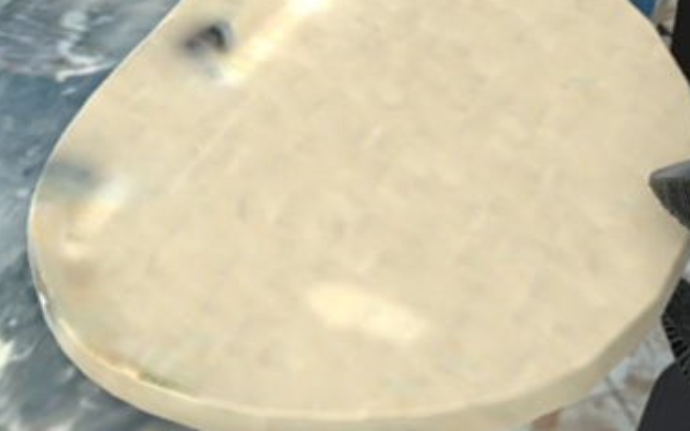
lens-to-round wooden board at pixel (430, 78) distance - 68.9 cm
lens-to-spot at (498, 381) distance - 55.4 cm
lens-to-spot at (520, 365) distance - 56.0 cm
lens-to-spot at (271, 252) distance - 60.8 cm
lens-to-spot at (415, 357) distance - 56.4 cm
lens-to-spot at (58, 17) distance - 77.1 cm
the spot at (478, 328) depth - 57.4 cm
